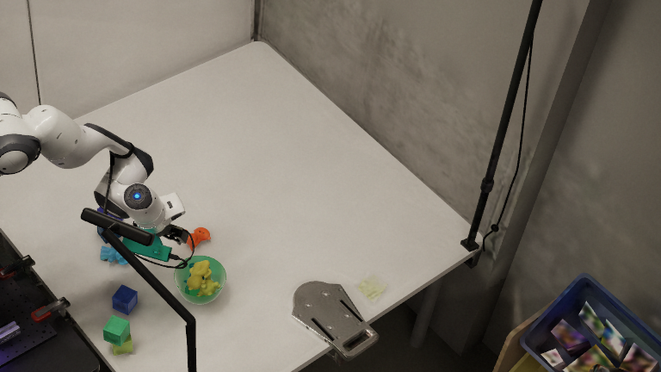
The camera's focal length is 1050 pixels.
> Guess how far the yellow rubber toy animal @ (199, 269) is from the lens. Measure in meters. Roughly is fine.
3.1
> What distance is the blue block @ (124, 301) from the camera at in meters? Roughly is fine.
3.0
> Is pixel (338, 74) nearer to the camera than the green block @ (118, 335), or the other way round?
green block @ (118, 335)
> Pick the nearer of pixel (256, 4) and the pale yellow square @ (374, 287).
pale yellow square @ (374, 287)
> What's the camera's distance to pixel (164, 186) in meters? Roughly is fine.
3.4
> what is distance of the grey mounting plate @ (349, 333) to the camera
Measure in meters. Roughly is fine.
3.1
